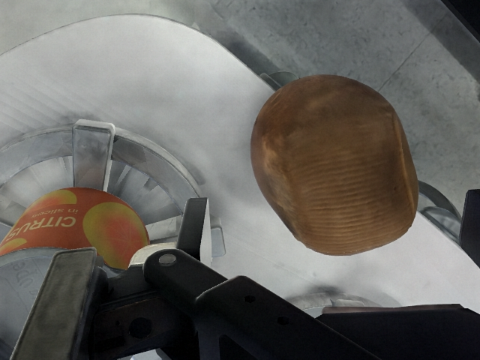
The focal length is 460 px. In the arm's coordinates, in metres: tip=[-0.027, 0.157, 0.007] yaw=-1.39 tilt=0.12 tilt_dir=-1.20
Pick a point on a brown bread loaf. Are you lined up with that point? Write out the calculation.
Brown bread loaf: pixel (313, 150)
Spot straight below the gripper: (318, 191)
Gap right in the picture ≈ -0.001 m
Gap up in the picture ≈ 0.016 m
Picture right, in the arm's axes = (cos(yaw), sin(yaw)) = (cos(-1.39), sin(-1.39)) = (0.180, -0.984)
Picture up, in the arm's axes = (-sin(yaw), cos(yaw)) = (0.984, 0.180)
Move = gap right · picture right + gap up · picture up = -0.001 · (0.180, -0.984) + 0.016 · (0.984, 0.180) = (0.016, 0.004) m
New position = tip + move = (-0.027, 0.157) + (0.016, 0.004) = (-0.011, 0.161) m
Distance to move = √(0.016² + 0.004²) = 0.016 m
Lined up (within 0.02 m)? 0.016 < 0.02, so yes
